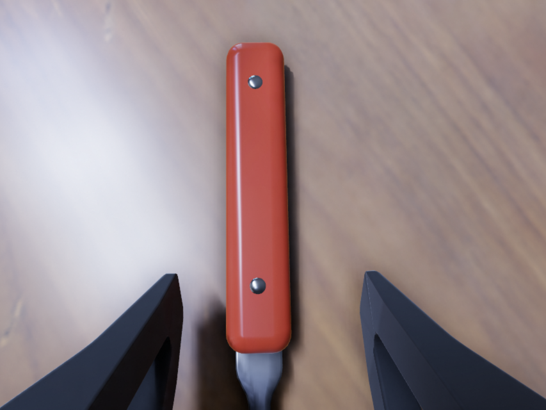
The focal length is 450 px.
> How far does the camera sit from the spot at pixel [386, 394]?
It's about 9.4 centimeters away.
> I'd like to know which is nearer the camera: the spot at pixel [88, 44] or the fork at pixel [245, 241].
The nearer one is the fork at pixel [245, 241].
> How far away does the spot at pixel [434, 154] sit from the point where this was shot?
13.4 centimeters.
> If I drew a straight line from the spot at pixel [208, 291] to the fork at pixel [245, 241], how long would it be?
They're about 2.0 centimeters apart.
> Are the camera and the spot at pixel [534, 278] separated by more than 30 centimeters? (Y/N)
N
> Say the depth of the spot at pixel [214, 179].
I'd estimate 13.1 centimeters.
